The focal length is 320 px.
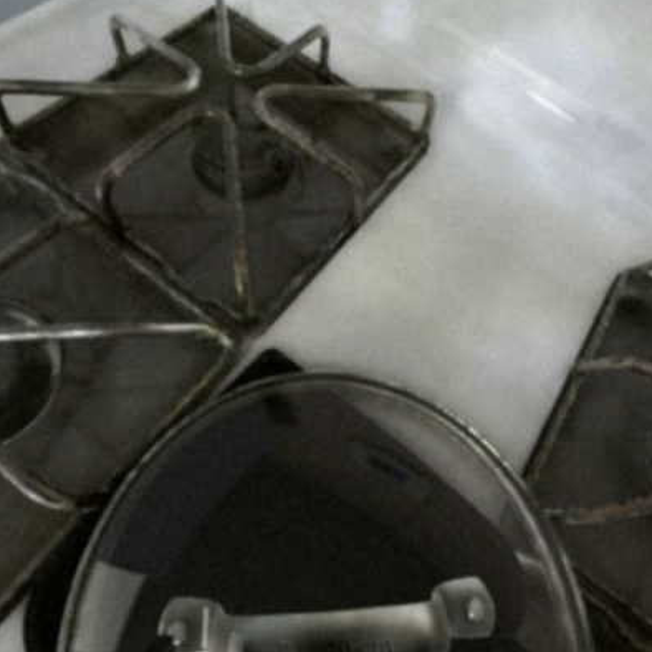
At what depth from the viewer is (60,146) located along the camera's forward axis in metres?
0.25

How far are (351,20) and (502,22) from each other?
0.407 feet

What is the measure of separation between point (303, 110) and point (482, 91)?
14.9 centimetres

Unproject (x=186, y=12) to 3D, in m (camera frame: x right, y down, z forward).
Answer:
(-0.122, -0.253, 0.320)

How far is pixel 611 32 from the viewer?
25.8 centimetres

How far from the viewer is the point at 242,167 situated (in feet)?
0.78

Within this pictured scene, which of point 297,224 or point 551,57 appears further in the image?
point 551,57

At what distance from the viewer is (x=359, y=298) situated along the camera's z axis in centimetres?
21.7

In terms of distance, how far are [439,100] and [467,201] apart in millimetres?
105

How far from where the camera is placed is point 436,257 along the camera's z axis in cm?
24.2

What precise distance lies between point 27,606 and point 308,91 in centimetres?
31.7

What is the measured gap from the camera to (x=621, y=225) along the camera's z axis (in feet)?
0.93

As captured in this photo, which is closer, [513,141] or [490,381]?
[490,381]

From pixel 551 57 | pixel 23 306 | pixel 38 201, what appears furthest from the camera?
pixel 551 57

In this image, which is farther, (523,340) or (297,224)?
(297,224)

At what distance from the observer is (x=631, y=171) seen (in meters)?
0.29

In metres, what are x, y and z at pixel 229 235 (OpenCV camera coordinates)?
(-0.073, -0.058, 0.248)

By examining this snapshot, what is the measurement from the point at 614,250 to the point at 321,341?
24.1 cm

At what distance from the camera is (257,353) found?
190 mm

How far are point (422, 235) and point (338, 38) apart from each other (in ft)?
0.69

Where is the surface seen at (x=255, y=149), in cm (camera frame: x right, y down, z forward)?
(-5.0, -11.1, 24.2)

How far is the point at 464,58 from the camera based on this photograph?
1.019 ft

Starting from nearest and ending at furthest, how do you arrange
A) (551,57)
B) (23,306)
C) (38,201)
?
1. (23,306)
2. (38,201)
3. (551,57)
